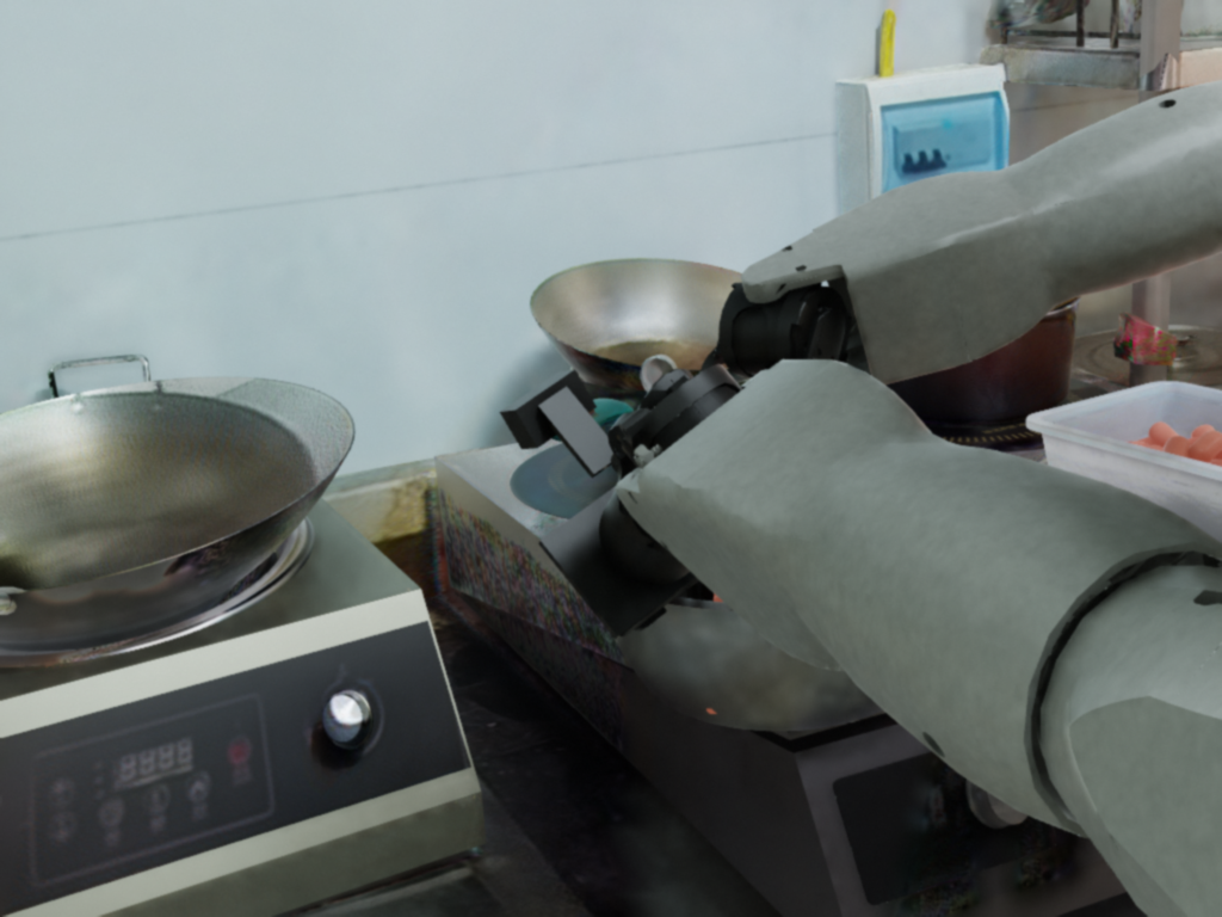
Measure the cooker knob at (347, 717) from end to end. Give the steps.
True size ≈ 4.2 cm
Edges: (347, 689), (347, 749)
Size in the image = 749 − 689 = 60 px
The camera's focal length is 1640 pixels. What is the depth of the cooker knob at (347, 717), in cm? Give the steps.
Distance = focal length × true size / size in the image = 1640 × 4.2 / 60 = 114.8 cm
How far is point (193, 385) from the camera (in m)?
1.41
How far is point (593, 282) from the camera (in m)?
1.55
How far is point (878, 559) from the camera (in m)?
0.54
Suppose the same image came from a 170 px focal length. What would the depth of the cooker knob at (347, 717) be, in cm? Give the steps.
Distance = focal length × true size / size in the image = 170 × 4.2 / 60 = 11.9 cm
